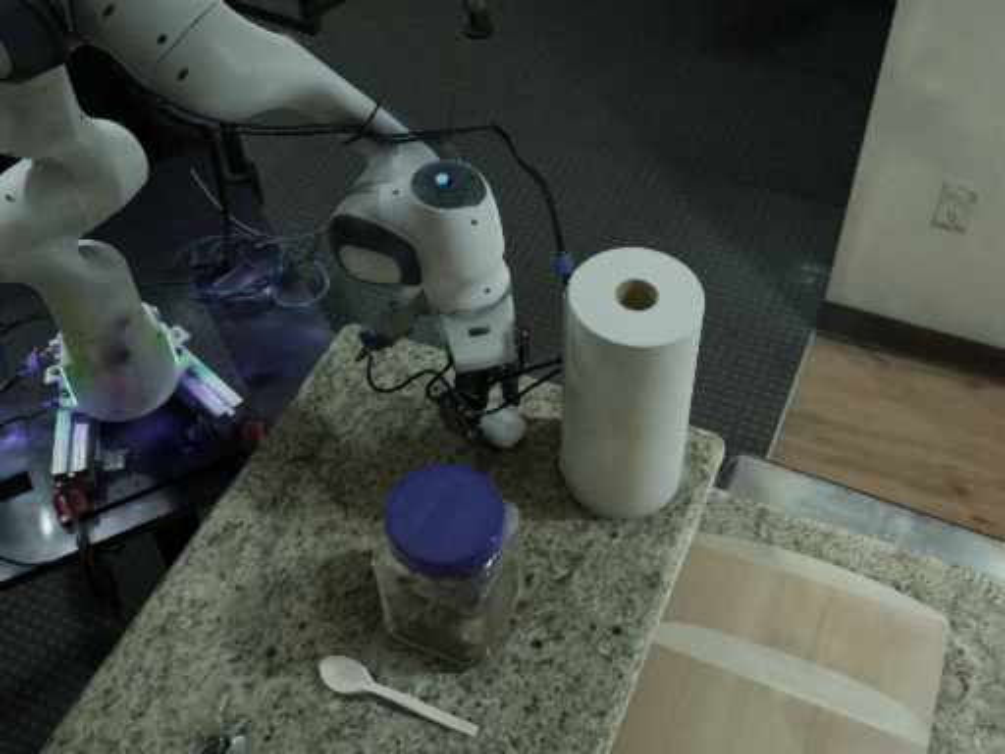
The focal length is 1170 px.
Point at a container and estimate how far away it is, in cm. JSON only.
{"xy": [479, 603], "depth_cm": 109.0}
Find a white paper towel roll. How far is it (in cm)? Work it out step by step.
Position in the image: (607, 429)
Opposite edges: (561, 379), (692, 386)
Span in the image = √((692 - 561)² + (386 - 379)²) = 131 px
True span ≈ 13.7 cm
Distance from the camera = focal length · true span / span in the image = 1170 · 13.7 / 131 = 122.4 cm
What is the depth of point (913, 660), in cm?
126.0
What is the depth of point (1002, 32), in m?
2.099
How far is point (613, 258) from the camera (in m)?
1.153
